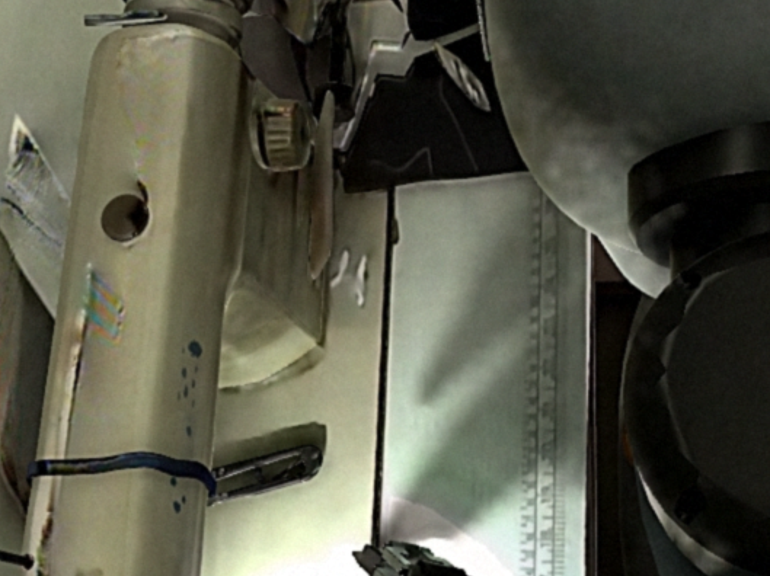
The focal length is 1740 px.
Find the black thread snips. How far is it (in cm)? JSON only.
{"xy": [315, 461], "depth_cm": 104.5}
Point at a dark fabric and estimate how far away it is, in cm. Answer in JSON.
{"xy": [427, 143], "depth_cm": 110.1}
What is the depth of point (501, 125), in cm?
108.9
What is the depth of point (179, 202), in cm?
91.8
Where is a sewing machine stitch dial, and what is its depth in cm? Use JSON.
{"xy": [280, 147], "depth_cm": 98.1}
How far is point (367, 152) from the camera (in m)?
1.11
